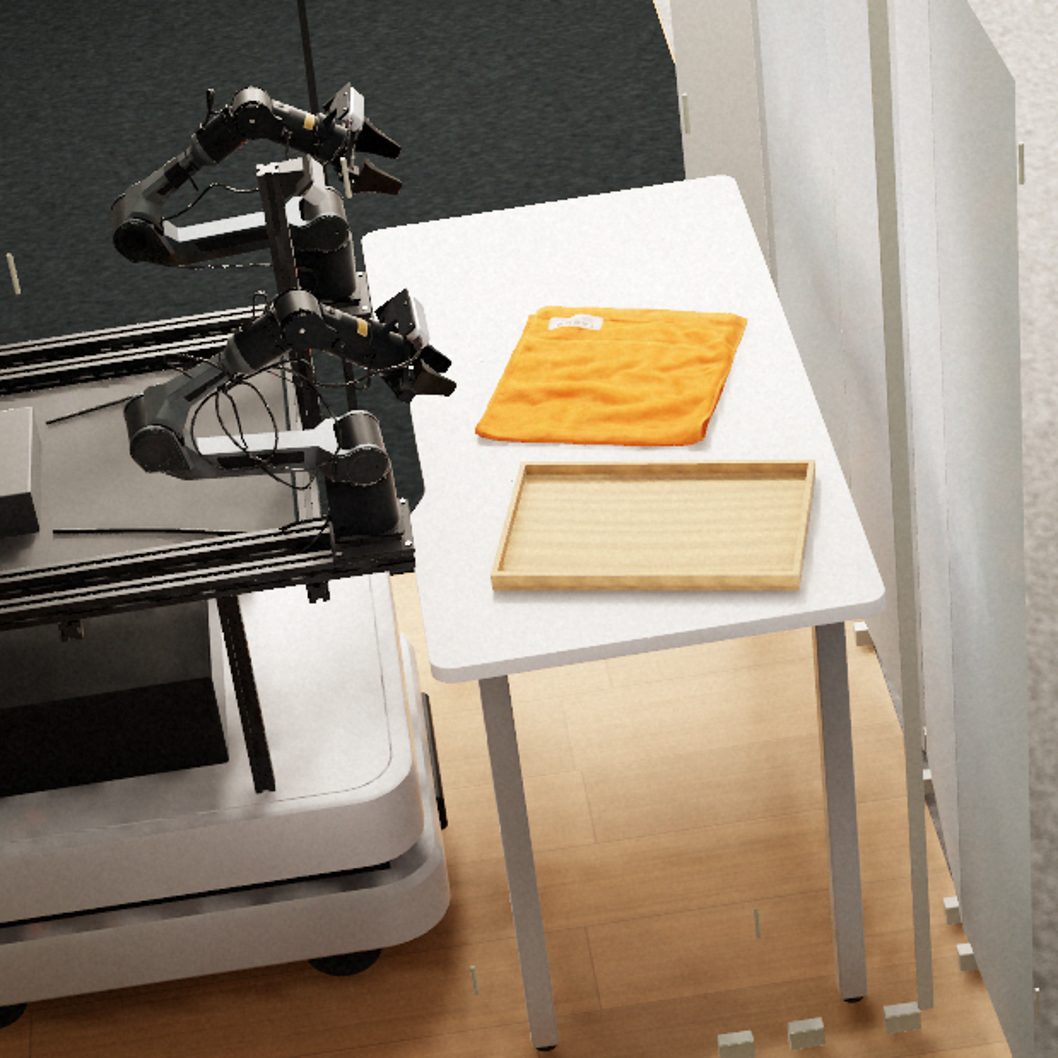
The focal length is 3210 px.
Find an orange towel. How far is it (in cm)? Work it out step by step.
Position in the image: (561, 351)
Opposite edges: (504, 372), (726, 380)
Size in the image = sqrt((726 - 504)^2 + (380 - 372)^2) = 222 px
True size: about 33.2 cm
Depth = focal length * true size / size in the image = 3210 * 33.2 / 222 = 480.1 cm
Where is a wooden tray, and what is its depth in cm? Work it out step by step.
Position in the image: (636, 576)
Opposite edges: (496, 578), (793, 578)
Size in the image = 793 - 496 = 297 px
True size: about 39.4 cm
Depth = focal length * true size / size in the image = 3210 * 39.4 / 297 = 425.8 cm
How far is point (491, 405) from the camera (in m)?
4.63
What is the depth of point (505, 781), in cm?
434.7
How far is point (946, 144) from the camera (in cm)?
386.6
